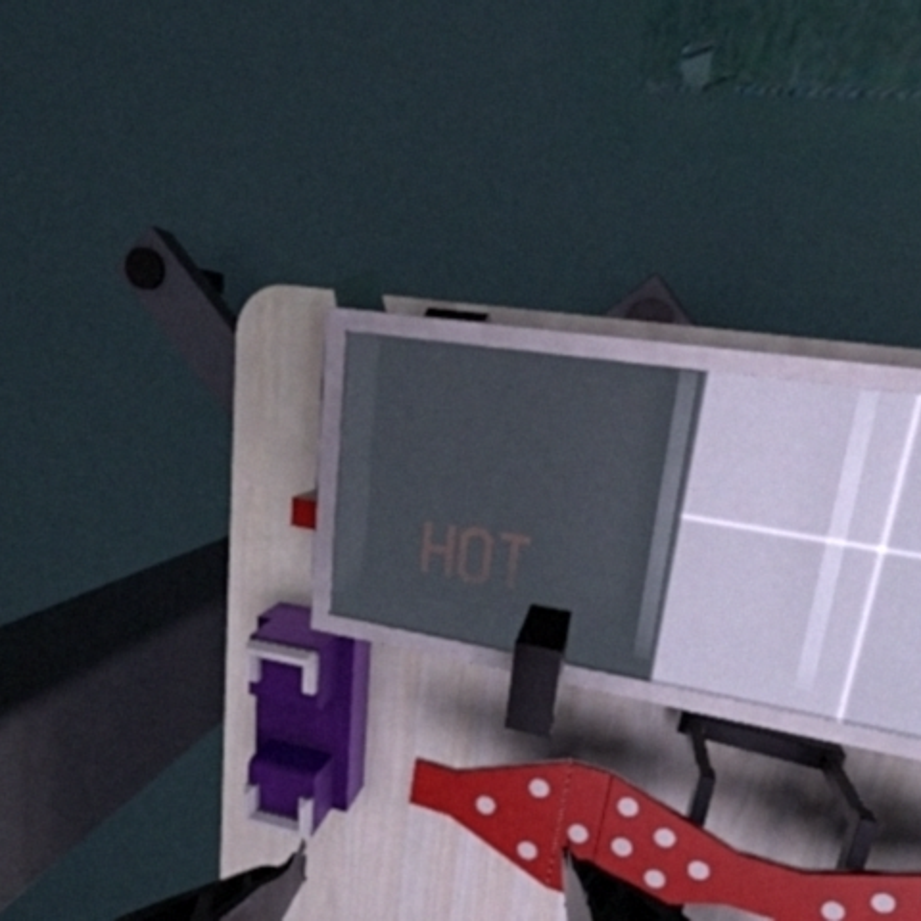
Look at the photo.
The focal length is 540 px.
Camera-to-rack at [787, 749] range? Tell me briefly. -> Looks like 22 cm.
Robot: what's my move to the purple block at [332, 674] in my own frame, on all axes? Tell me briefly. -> 7 cm left, 0 cm up and 13 cm forward, gripper frame.
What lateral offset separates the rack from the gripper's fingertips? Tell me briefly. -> From here, 13 cm right.
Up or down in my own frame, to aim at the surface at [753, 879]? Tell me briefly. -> Head down to aim at the surface at [753, 879].
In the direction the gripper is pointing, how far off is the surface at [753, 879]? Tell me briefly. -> Looks like 8 cm.
